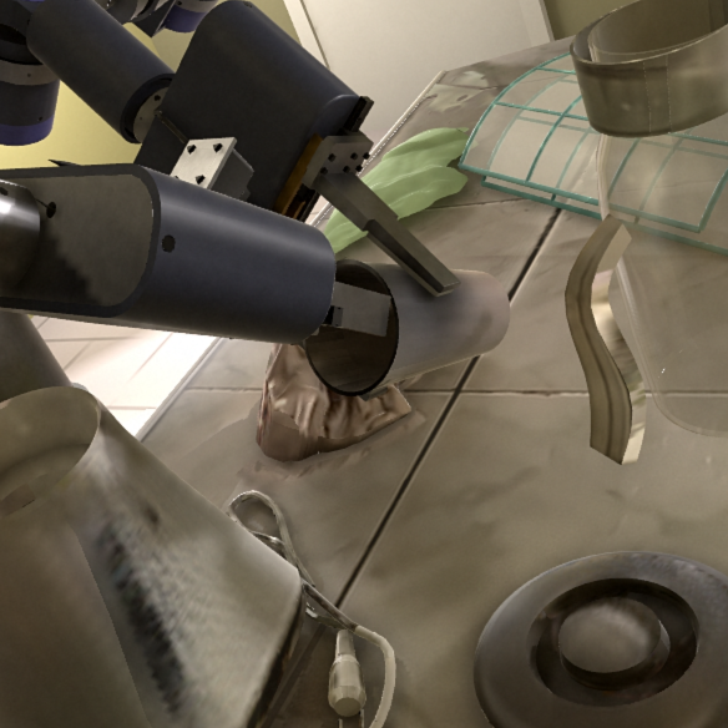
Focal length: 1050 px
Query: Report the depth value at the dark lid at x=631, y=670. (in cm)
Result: 46.4
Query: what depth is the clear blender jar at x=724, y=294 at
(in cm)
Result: 52.4
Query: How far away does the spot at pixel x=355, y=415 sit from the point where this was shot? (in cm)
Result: 72.7
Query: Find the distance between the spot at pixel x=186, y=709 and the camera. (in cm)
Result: 49.7
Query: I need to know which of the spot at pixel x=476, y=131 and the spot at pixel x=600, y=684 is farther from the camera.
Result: spot at pixel x=476, y=131
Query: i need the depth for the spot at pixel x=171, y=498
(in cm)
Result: 52.1
